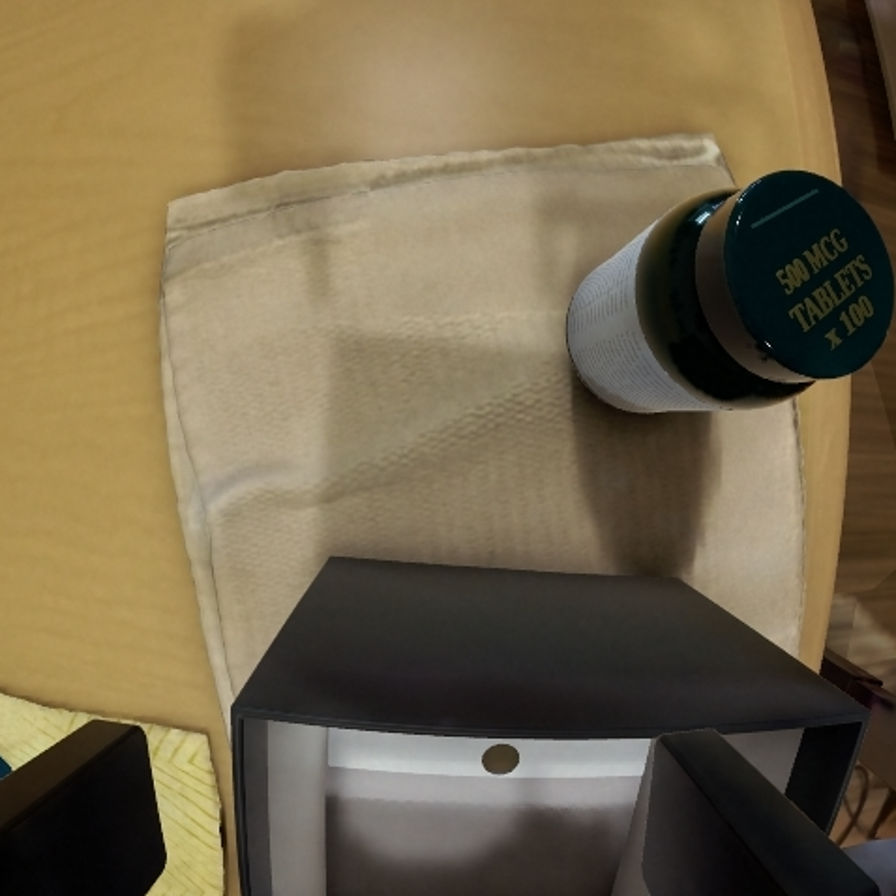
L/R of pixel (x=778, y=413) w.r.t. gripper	right
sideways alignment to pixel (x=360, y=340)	left by 22 mm
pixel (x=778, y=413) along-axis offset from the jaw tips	131 mm
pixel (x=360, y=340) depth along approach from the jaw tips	123 mm
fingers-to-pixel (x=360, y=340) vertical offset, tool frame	up by 85 mm
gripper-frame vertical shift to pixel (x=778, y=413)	up by 64 mm
